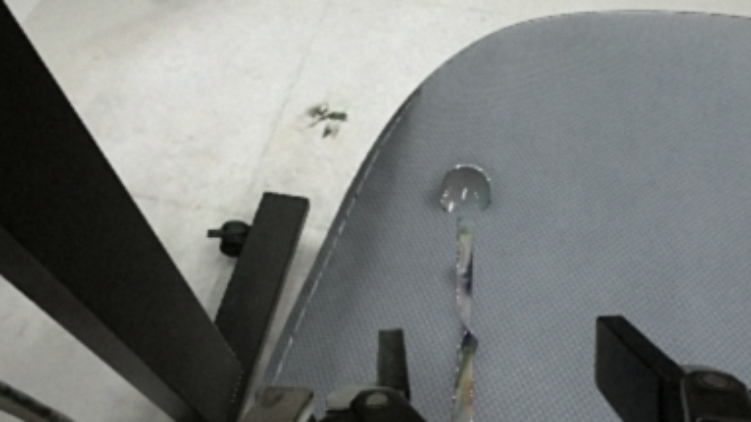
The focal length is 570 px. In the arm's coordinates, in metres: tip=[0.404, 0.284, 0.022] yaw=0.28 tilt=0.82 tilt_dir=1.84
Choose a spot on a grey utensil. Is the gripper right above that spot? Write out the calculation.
Grey utensil: pixel (467, 364)
Going straight down, the gripper lands at: (472, 410)
Error right in the picture ≈ 0.000 m
Error up in the picture ≈ 0.019 m
Picture right, in the arm's axes = (cos(yaw), sin(yaw)) = (cos(0.28), sin(0.28)) = (0.961, 0.276)
Picture up, in the arm's axes = (-sin(yaw), cos(yaw)) = (-0.276, 0.961)
Move = error right × picture right + error up × picture up = 0.000 × (0.961, 0.276) + 0.019 × (-0.276, 0.961) = (-0.005, 0.018) m
Goal = tip + move = (0.404, 0.284) + (-0.005, 0.018) = (0.399, 0.302) m
Distance to move = √((-0.005)² + 0.018²) = 0.019 m
Lined up (within 0.02 m)? 0.019 < 0.02, so yes
